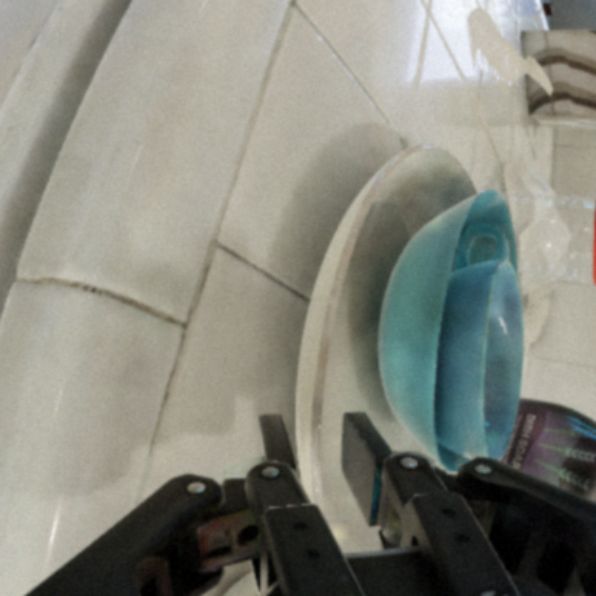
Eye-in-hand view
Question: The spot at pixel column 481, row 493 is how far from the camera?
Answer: 11.6 centimetres

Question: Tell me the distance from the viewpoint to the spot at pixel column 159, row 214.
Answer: 14.6 centimetres

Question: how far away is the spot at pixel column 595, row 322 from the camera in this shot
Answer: 61.6 centimetres

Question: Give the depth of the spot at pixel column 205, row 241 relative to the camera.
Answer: 16.5 centimetres

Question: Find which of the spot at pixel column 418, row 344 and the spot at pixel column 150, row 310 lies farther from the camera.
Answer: The spot at pixel column 418, row 344

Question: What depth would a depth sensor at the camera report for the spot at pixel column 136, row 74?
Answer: 15.3 centimetres

